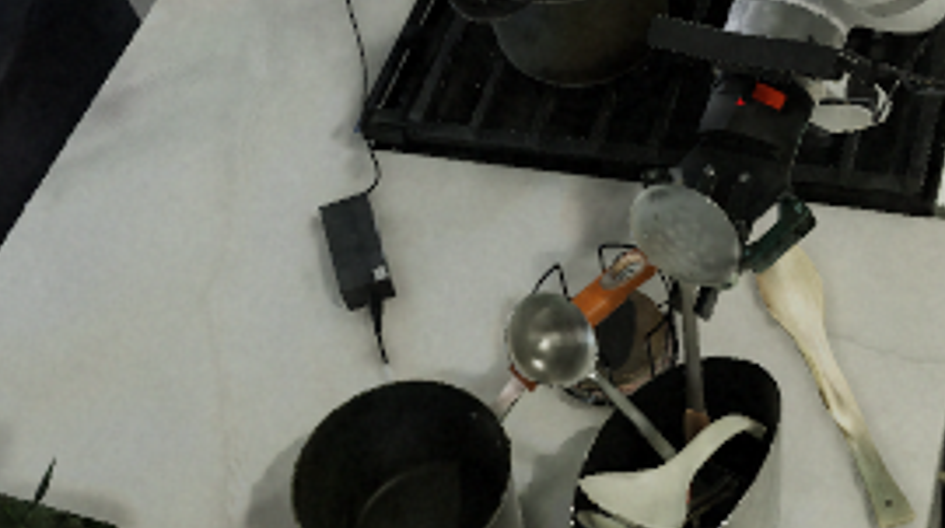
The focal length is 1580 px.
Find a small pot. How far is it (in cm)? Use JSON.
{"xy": [390, 480], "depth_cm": 131.6}
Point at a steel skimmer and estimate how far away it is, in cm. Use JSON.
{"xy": [687, 236], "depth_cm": 107.4}
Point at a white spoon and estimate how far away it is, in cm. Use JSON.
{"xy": [638, 505], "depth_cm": 112.4}
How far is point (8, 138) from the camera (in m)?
1.823
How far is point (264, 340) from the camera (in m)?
1.439
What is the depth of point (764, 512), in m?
1.142
